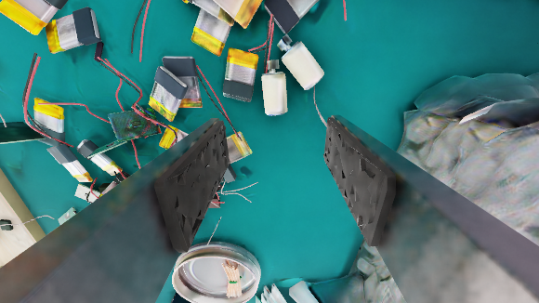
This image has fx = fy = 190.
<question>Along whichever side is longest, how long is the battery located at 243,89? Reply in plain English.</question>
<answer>My estimate is 0.031 m.</answer>
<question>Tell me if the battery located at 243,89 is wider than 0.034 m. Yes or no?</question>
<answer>No</answer>
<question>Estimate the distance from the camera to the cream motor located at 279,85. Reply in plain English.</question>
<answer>The camera is 0.116 m from the cream motor located at 279,85.</answer>
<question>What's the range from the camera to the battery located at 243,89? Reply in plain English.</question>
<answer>0.128 m from the camera.</answer>
